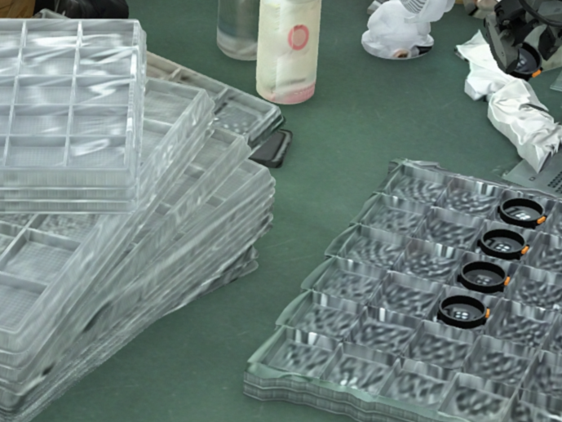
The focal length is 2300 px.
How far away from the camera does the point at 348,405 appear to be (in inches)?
83.38

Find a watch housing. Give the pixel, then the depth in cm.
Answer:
(511, 250), 232.8 cm

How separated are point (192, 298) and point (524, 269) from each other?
0.336 m

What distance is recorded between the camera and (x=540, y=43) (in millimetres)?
2416

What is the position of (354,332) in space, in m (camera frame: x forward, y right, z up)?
(2.201, 0.070, -0.117)

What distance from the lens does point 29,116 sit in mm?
2166

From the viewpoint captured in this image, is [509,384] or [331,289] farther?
[331,289]

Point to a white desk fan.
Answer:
(403, 23)

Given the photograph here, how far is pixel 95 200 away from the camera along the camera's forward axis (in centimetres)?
208.8

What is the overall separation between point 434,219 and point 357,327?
0.231 metres

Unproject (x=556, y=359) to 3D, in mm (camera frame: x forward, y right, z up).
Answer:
(2177, 262, -141)

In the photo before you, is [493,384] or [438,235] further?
[438,235]

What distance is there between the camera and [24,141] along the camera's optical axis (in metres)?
2.122

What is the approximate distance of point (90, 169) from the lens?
207.7cm

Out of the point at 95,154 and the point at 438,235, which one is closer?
the point at 95,154

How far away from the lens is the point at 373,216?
7.853 ft

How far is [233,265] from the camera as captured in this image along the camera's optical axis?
7.573ft

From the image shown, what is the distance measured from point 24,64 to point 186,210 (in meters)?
0.217

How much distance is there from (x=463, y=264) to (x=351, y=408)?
10.44 inches
